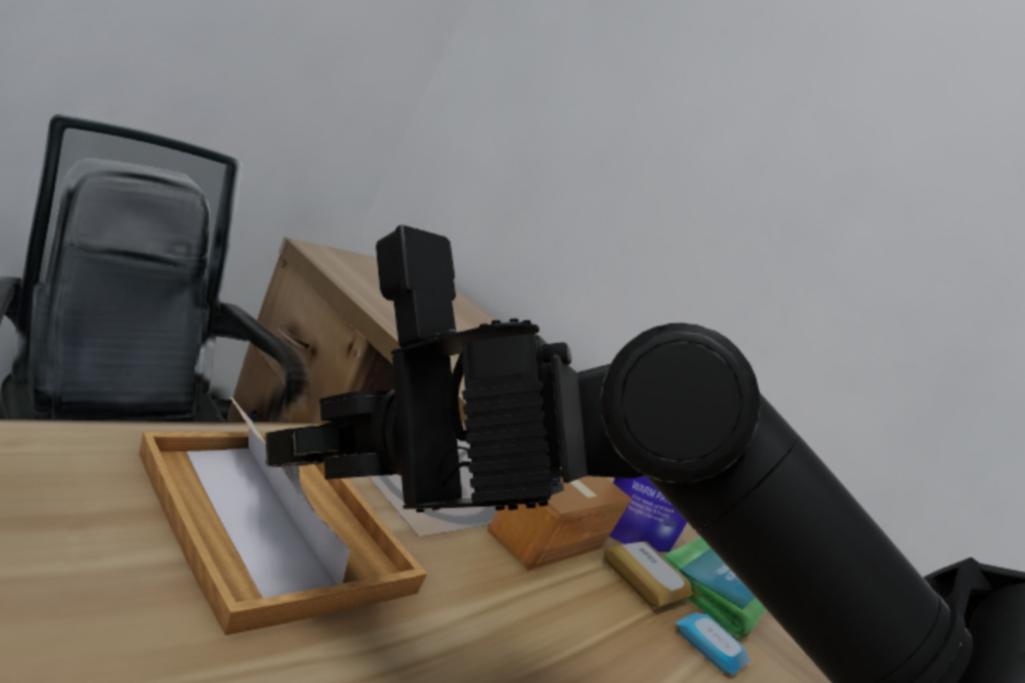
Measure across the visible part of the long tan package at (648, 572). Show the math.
Actual span ≈ 9.5 cm
Endpoints: (620, 544), (676, 601)
Apparent span = √((676 - 620)² + (601 - 544)²) = 80 px
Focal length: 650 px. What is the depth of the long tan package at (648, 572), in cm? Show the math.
Depth = focal length × actual span / apparent span = 650 × 9.5 / 80 = 77.2 cm
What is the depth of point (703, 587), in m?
0.756
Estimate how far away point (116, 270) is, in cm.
93.3
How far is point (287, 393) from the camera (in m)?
1.144
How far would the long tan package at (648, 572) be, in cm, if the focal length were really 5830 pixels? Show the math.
Depth = focal length × actual span / apparent span = 5830 × 9.5 / 80 = 692.3 cm
